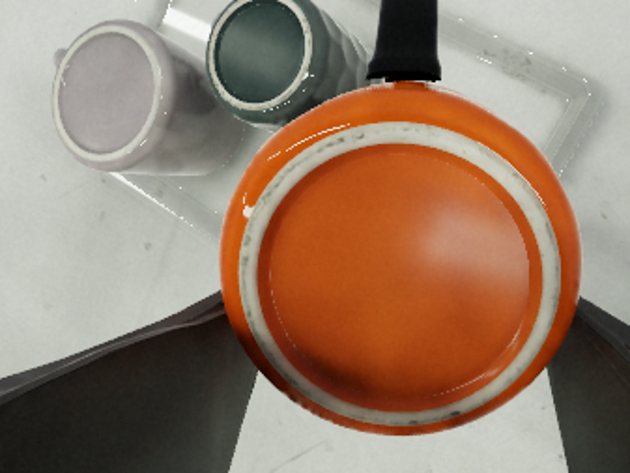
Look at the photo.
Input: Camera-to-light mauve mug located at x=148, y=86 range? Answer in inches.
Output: 13.9 inches
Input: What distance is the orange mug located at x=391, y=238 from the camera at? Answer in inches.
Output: 4.2 inches
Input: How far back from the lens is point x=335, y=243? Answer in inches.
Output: 4.3 inches
